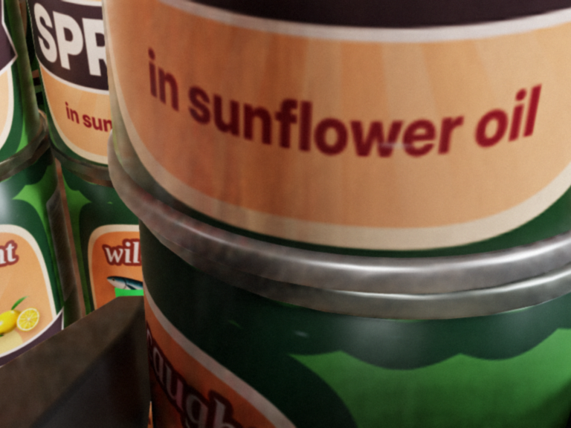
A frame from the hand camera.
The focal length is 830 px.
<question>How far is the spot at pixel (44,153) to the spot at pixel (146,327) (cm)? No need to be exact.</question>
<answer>12</answer>
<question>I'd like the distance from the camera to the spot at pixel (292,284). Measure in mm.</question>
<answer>68</answer>
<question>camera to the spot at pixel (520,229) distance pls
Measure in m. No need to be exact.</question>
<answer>0.07</answer>
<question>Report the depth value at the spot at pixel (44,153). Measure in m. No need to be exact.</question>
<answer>0.20</answer>
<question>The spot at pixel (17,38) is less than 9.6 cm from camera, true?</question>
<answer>No.</answer>
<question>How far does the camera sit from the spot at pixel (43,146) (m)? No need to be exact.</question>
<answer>0.20</answer>
